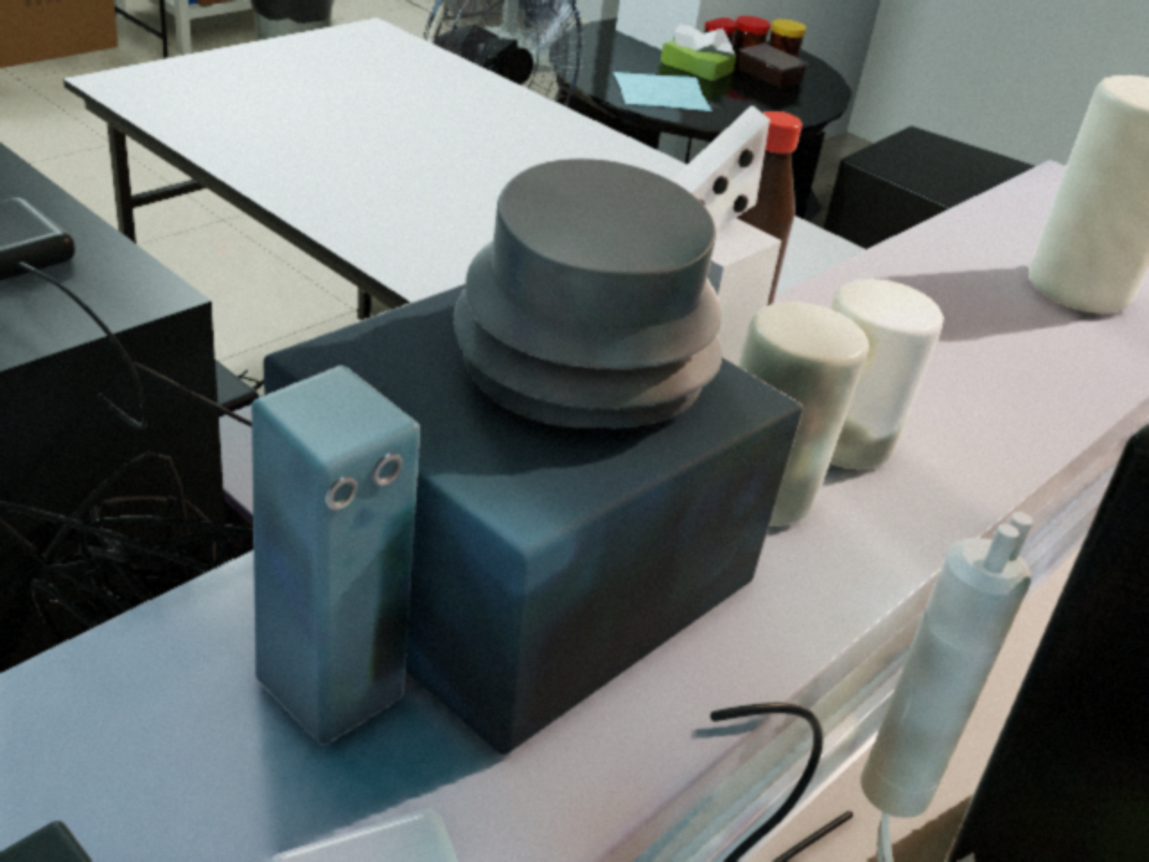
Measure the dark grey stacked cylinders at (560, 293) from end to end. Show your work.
Real span ~ 16.1 cm
Opposite edges: (461, 293), (716, 293)
Span in pixels = 716 - 461 = 255 px
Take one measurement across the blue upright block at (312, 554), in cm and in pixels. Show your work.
Real span ~ 9.4 cm
Opposite edges: (253, 554), (412, 554)
Span in pixels = 412 - 253 = 159 px
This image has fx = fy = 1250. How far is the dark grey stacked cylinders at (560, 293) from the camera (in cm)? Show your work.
Depth = focal length * real span / span in pixels = 1250 * 16.1 / 255 = 78.9 cm
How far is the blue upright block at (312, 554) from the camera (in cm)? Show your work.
Depth = focal length * real span / span in pixels = 1250 * 9.4 / 159 = 73.9 cm
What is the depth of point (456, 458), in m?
0.74
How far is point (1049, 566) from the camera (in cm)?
137.6
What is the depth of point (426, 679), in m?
0.80
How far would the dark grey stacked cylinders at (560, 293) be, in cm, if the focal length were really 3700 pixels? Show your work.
Depth = focal length * real span / span in pixels = 3700 * 16.1 / 255 = 233.6 cm
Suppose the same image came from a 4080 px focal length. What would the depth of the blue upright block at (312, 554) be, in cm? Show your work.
Depth = focal length * real span / span in pixels = 4080 * 9.4 / 159 = 241.2 cm
